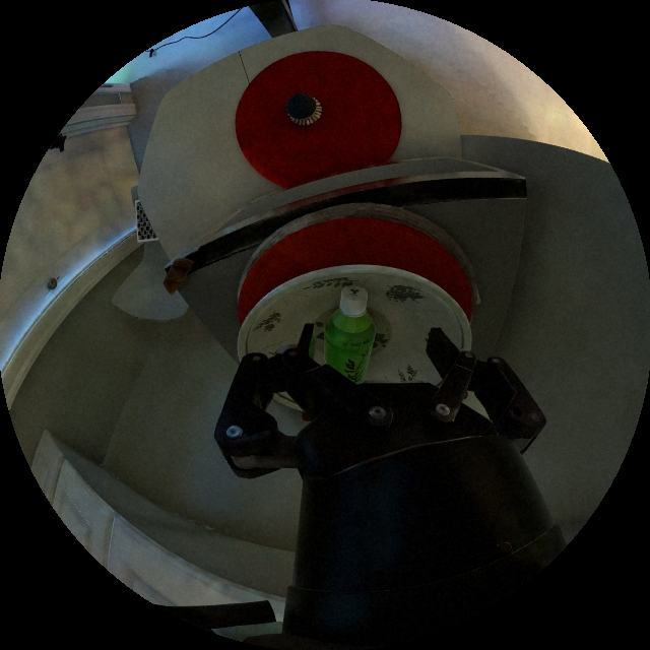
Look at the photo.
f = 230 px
Question: Please identify which of the dish scrub brush at pixel x=301, y=108 and the white bottle cap at pixel x=355, y=303 is nearest the camera. Tell me briefly.
Answer: Looks like the white bottle cap.

Question: How much more distant than point x=374, y=547 is point x=196, y=118? Tell me briefly.
Answer: 12 inches farther.

Question: Depth check: is point x=352, y=373 in front of point x=89, y=342 from the camera's point of view?
Answer: Yep

Question: Tell which is farther away: point x=409, y=326 or point x=467, y=253. Tell me briefly.
Answer: Point x=409, y=326 is farther.

Question: Looking at this photo, what's the depth of point x=485, y=274? Tell me briefly.
Answer: About 11 inches from the camera.

Question: In the actual world, the dish scrub brush at pixel x=301, y=108 is how far from the white bottle cap at pixel x=355, y=303? Tell me briefly.
Answer: Around 15 inches.

